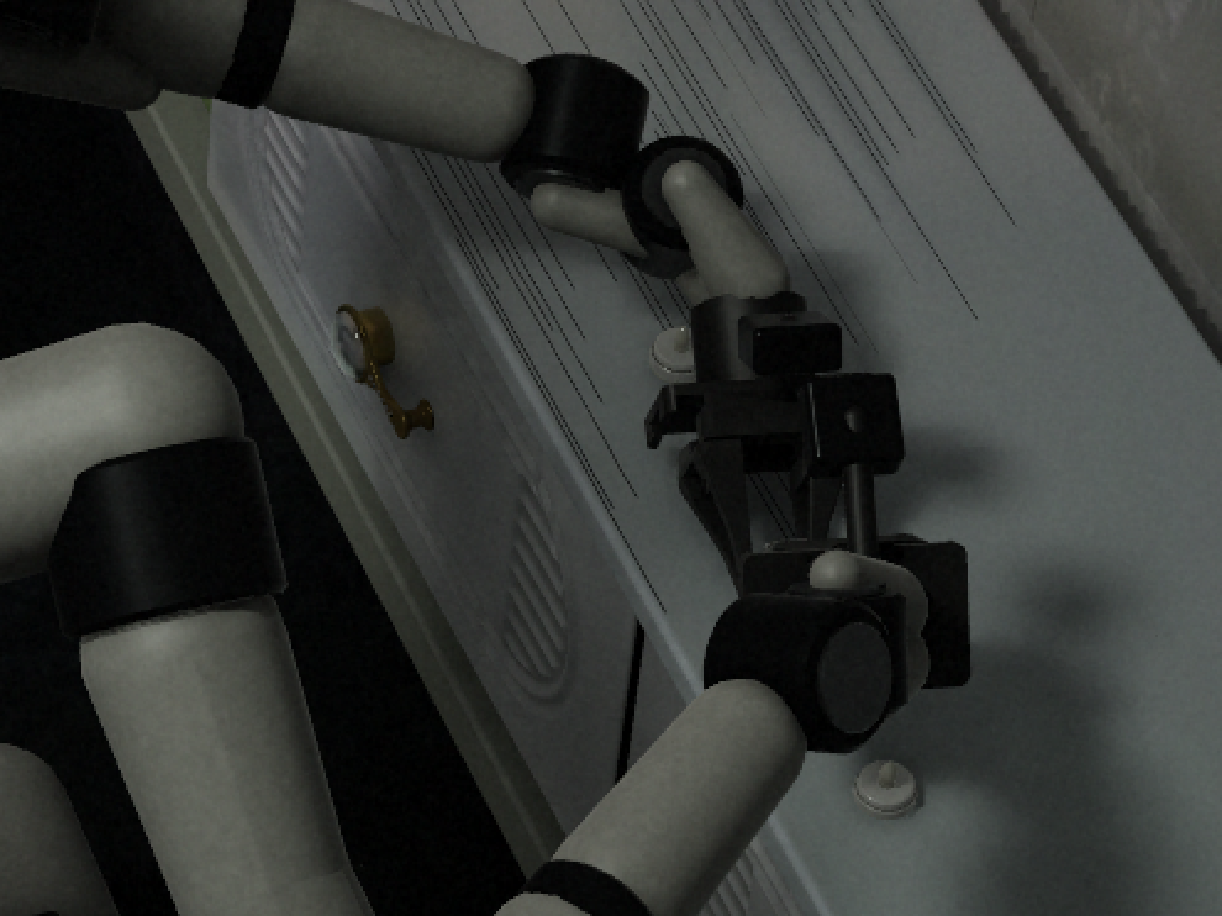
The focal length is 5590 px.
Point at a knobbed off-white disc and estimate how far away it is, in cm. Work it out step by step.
Position in the image: (875, 781)
Edge pixels: (851, 790), (918, 790)
Span in the image = 918 - 851 = 67 px
Real span ≈ 3.1 cm
Distance from the camera = focal length * real span / span in the image = 5590 * 3.1 / 67 = 258.6 cm
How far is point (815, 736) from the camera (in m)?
2.298
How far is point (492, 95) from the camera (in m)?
2.644
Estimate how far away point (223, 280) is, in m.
3.223
